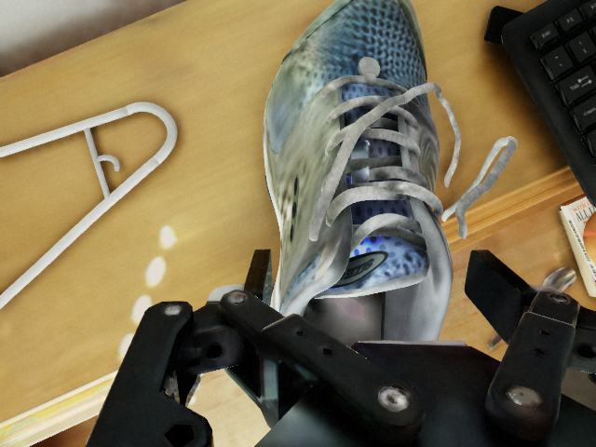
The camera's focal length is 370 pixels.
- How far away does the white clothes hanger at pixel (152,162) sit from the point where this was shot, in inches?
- Somewhere near 10 inches.
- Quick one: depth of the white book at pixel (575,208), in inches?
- Approximately 25 inches.
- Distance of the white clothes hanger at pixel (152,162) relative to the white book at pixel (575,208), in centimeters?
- About 70 centimeters, straight-line.
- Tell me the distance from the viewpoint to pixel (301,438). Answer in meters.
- 0.07 meters or so.
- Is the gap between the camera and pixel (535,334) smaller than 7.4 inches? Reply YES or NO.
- YES
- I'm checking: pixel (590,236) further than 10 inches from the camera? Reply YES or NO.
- YES
